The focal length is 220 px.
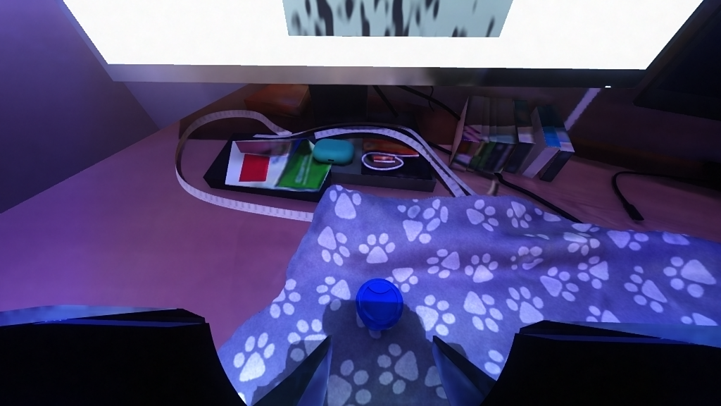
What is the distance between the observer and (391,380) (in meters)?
0.18

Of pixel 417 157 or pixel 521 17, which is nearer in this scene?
pixel 521 17

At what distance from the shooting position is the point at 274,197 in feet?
1.02

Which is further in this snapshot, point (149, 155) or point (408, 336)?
point (149, 155)

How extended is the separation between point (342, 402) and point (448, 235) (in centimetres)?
17.0

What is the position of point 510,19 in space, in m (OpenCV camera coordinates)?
(0.145, -0.177, 0.210)

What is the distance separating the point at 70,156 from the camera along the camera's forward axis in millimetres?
920

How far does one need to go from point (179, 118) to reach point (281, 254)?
113.0 cm

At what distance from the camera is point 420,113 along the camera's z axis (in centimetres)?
46.6

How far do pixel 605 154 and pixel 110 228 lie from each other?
2.475 feet

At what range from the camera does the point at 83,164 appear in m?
0.96

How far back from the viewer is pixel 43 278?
0.779 feet

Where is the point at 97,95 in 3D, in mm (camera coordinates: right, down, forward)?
(-1122, -458, 933)

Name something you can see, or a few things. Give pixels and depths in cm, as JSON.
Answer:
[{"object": "leaflet", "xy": [259, 166], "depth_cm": 31.9}, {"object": "small blue container", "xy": [380, 313], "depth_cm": 16.7}]

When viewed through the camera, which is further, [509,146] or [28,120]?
[28,120]

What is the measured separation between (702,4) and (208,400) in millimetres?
415

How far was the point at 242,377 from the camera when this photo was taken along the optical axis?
7.04 inches

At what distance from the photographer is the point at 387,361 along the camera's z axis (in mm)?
185
